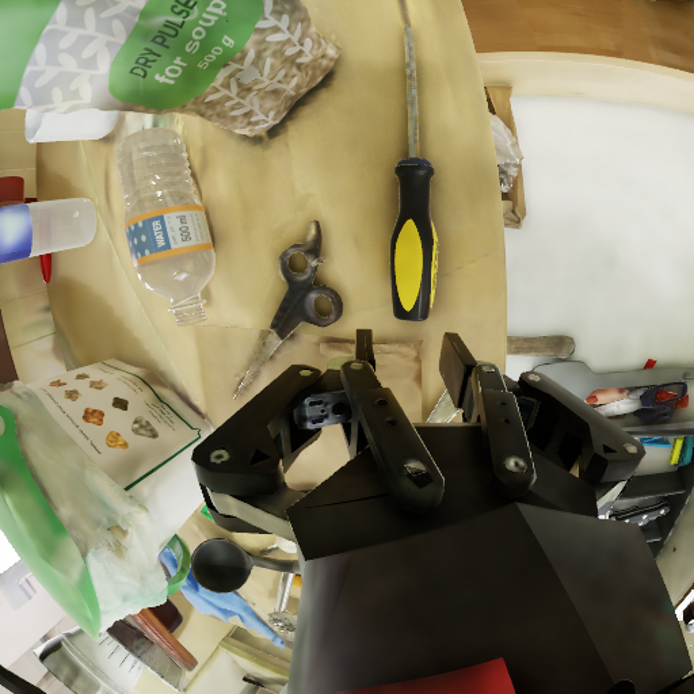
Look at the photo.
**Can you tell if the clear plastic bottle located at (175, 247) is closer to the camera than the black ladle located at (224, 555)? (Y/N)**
Y.

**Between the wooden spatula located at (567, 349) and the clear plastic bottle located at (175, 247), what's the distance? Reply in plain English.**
Measured in 3D, the distance from the wooden spatula located at (567, 349) to the clear plastic bottle located at (175, 247) is 415 millimeters.

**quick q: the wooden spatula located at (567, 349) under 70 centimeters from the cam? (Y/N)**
Y.

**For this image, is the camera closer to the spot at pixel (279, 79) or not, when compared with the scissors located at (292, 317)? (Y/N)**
Y.

